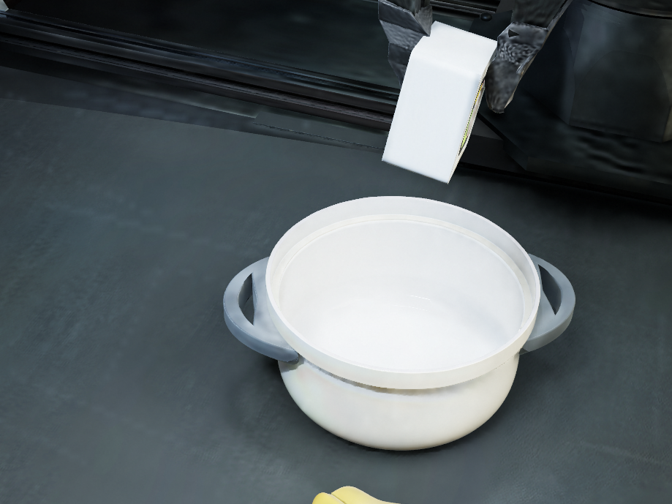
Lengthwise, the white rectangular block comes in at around 50 mm.
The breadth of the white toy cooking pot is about 123 mm.
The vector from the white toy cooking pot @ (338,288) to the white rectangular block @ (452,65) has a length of 220 mm.
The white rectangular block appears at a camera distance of 315 mm.
